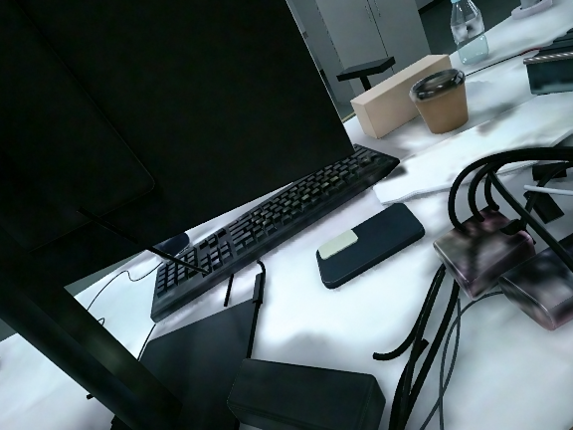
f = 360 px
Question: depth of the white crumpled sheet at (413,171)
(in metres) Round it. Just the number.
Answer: 0.49

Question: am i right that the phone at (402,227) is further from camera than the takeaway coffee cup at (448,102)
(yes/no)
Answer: No.

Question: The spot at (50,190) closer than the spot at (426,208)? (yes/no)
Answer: Yes.

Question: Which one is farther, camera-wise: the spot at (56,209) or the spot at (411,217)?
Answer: spot at (411,217)

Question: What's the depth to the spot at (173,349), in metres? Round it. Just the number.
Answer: 0.43

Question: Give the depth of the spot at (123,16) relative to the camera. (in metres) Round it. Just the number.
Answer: 0.25

